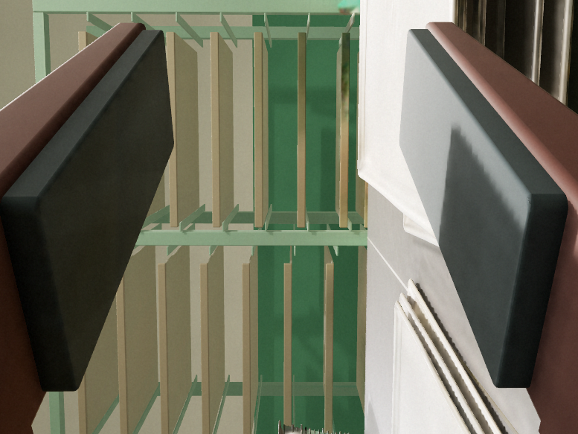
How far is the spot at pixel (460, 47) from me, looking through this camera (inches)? Approx. 3.5 in
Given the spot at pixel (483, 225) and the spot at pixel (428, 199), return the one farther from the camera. The spot at pixel (428, 199)
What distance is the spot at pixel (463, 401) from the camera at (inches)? Approx. 19.8 in
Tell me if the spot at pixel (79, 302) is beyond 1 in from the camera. Yes
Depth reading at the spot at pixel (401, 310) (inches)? Approx. 28.8 in
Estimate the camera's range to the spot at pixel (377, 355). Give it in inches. Approx. 44.3 in
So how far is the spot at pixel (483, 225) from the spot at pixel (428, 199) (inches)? Approx. 1.0 in
